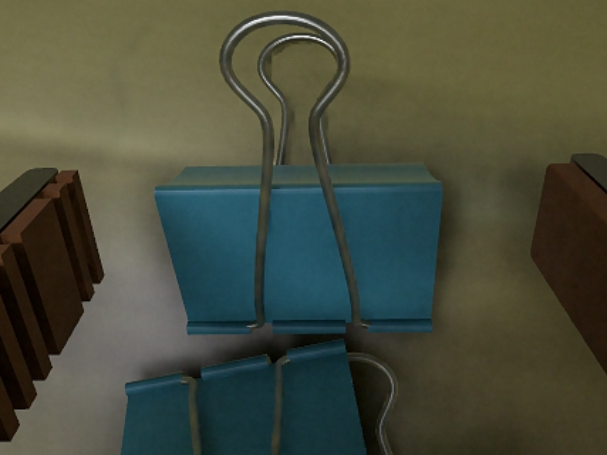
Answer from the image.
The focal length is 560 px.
Work out how far the spot at (68, 228) is from the camera's viewpoint. (in inches) Roughly is fine. Don't use digits.
Three inches.
depth of the spot at (387, 276)
(in inches) Roughly is fine. Don't use digits.
Four inches.
depth of the blue binder clip at (283, 243)
(in inches) Roughly is fine. Don't use digits.
Three inches.
Distance of the spot at (196, 403) from camera < 7 inches? (Y/N)
Y.
